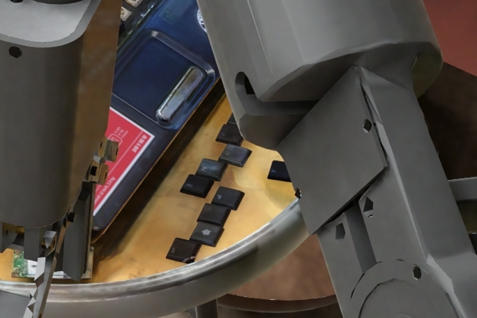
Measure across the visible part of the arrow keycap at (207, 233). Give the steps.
Physical span: about 1.7 cm
Opposite edges: (193, 229), (219, 238)
Span in pixels = sqrt((219 - 193)^2 + (238 - 229)^2) = 28 px
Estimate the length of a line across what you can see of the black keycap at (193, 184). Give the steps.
Physical span: about 1.8 cm
Opposite edges: (184, 182), (210, 189)
Span in pixels = sqrt((210 - 184)^2 + (189 - 182)^2) = 27 px
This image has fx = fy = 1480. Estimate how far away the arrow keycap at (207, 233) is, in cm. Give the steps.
Depth = focal length * physical span / span in pixels = 1480 * 1.7 / 28 = 89.9 cm
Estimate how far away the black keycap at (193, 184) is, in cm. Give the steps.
Depth = focal length * physical span / span in pixels = 1480 * 1.8 / 27 = 98.7 cm
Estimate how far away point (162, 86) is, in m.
0.978
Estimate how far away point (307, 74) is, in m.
0.430
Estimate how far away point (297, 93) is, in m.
0.440
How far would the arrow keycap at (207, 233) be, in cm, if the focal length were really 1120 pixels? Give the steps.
Depth = focal length * physical span / span in pixels = 1120 * 1.7 / 28 = 68.0 cm
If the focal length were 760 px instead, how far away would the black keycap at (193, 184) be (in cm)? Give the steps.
Depth = focal length * physical span / span in pixels = 760 * 1.8 / 27 = 50.7 cm
